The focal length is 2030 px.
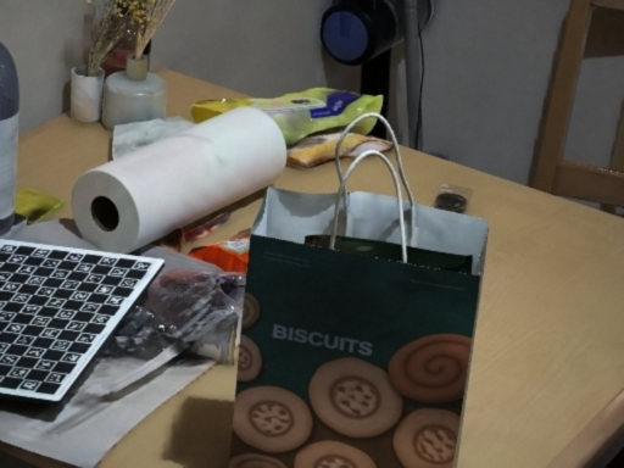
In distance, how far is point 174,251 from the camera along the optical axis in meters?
2.349

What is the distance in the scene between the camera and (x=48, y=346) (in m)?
2.079

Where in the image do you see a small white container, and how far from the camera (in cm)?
[89,95], 264.9 cm

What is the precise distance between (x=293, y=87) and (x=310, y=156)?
678 millimetres

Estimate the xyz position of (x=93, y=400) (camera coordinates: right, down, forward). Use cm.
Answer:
(-22.0, 16.8, 204.9)

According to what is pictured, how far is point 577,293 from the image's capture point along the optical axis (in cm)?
237.4

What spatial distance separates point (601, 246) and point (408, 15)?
2.858 ft

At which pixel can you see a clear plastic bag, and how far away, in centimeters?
(177, 290), 217.2 centimeters

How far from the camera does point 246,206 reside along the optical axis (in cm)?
249.2

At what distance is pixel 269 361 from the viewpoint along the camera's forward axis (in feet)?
6.154

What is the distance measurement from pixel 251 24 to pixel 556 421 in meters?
1.152

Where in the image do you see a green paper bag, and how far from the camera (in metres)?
(304, 357), 1.866 metres

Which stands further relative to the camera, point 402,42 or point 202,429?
point 402,42

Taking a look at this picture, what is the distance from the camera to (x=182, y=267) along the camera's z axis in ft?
7.603

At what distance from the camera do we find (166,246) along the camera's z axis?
7.726ft

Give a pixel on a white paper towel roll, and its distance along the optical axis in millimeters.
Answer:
(141, 196), 2291 millimeters

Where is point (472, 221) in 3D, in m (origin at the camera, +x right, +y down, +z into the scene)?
(0.149, -0.012, 1.895)

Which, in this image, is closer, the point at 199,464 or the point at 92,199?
the point at 199,464

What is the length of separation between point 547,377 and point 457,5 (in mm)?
1313

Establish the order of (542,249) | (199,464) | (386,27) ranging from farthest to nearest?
1. (386,27)
2. (542,249)
3. (199,464)

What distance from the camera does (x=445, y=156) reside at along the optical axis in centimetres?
341.3
